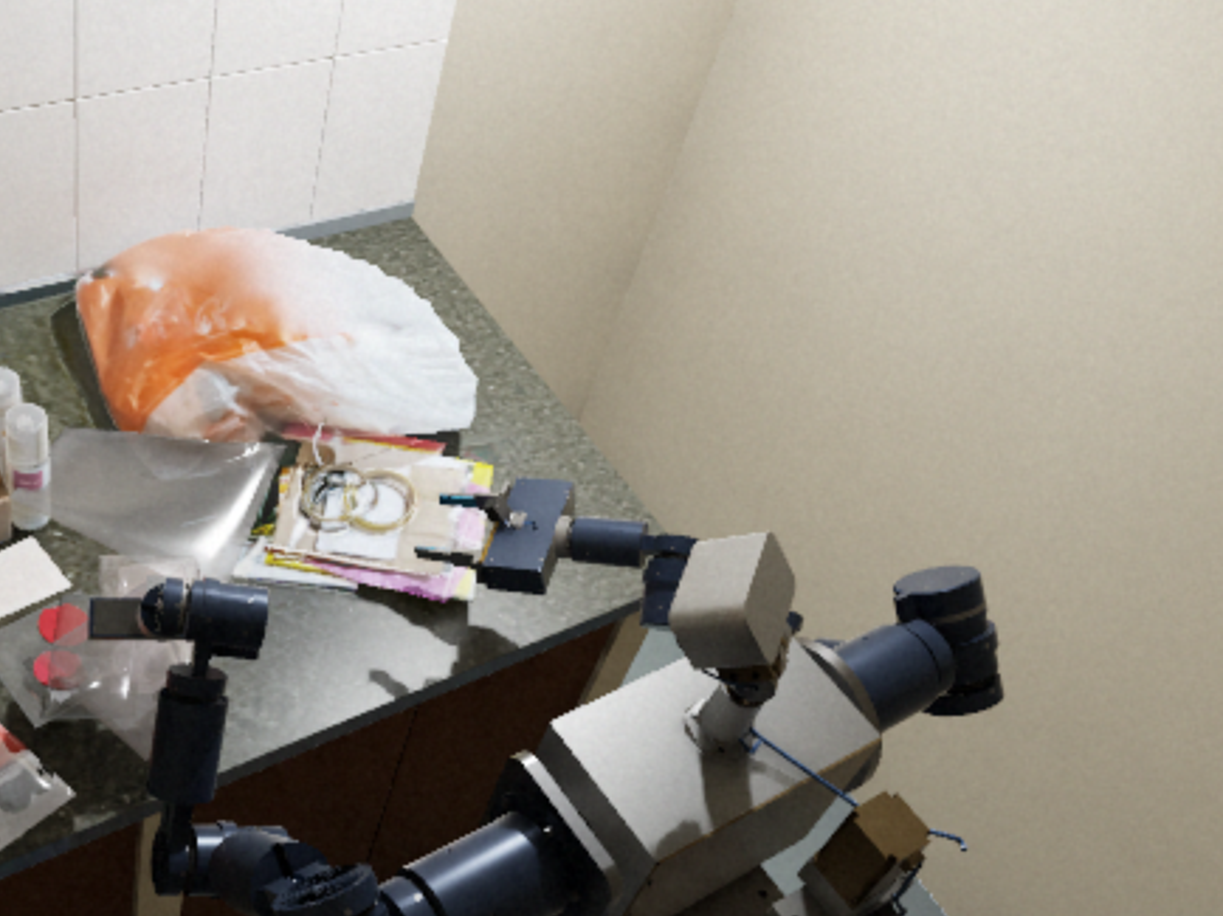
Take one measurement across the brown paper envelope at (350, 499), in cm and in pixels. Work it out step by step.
Actual size ≈ 22.4 cm
Edges: (287, 488), (447, 517)
Size in the image = √((447 - 287)² + (517 - 488)²) = 163 px
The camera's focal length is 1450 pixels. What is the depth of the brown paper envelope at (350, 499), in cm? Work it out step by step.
Distance from the camera = focal length · actual size / size in the image = 1450 · 22.4 / 163 = 199.3 cm
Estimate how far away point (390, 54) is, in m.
2.184
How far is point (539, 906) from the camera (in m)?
1.314
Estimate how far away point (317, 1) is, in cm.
204.3
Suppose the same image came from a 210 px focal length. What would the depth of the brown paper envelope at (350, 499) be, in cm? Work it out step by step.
Distance from the camera = focal length · actual size / size in the image = 210 · 22.4 / 163 = 28.9 cm
